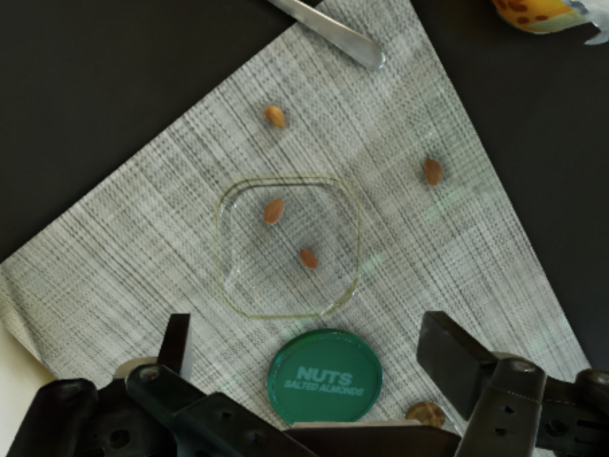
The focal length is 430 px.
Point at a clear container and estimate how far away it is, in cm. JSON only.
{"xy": [248, 270], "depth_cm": 29.2}
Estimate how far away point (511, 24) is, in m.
0.25
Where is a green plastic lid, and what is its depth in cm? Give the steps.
Location: (345, 375)
Edge pixels: (266, 378), (382, 373)
Apparent span = √((382 − 266)² + (378 − 373)²) = 116 px
Real span ≈ 8.6 cm
Distance = focal length × real span ÷ apparent span = 430 × 8.6 ÷ 116 = 31.9 cm
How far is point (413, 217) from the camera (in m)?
0.28
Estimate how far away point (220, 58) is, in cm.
24.9
